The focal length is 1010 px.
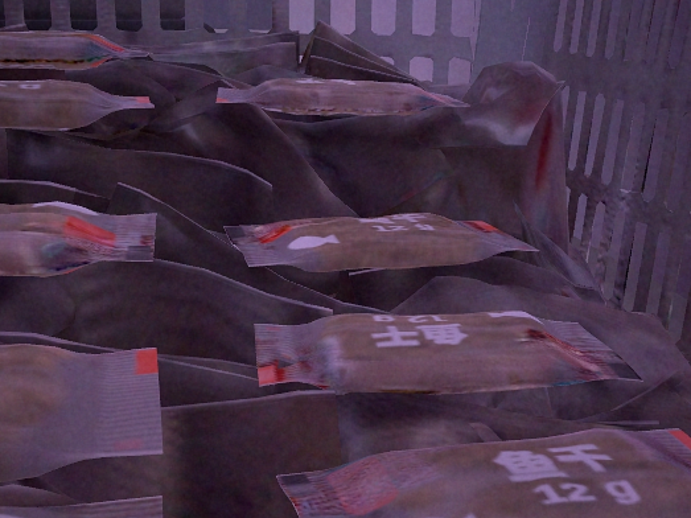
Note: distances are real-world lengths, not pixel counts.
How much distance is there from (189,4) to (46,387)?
0.968ft

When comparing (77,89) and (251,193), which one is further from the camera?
(251,193)

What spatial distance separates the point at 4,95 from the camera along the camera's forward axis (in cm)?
21.8

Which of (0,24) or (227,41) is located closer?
(227,41)

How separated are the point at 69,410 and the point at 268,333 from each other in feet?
0.295

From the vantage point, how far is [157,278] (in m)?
0.215

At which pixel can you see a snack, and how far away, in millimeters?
(32, 54), 268 millimeters

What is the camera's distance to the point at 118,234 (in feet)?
0.608

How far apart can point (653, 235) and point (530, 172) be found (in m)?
0.043

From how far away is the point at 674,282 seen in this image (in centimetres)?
28.4

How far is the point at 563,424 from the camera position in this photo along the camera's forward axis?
0.186 meters

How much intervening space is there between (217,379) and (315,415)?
0.025m

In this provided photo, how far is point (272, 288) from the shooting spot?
0.233 metres

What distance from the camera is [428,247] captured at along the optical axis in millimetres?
242

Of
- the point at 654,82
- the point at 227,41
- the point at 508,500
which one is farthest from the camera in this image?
the point at 227,41

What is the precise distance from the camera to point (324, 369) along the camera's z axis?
0.611 ft

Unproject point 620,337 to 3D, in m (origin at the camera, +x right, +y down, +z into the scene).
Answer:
(0.066, 0.019, 0.239)

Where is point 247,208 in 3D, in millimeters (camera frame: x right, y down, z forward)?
(-27, -14, 282)
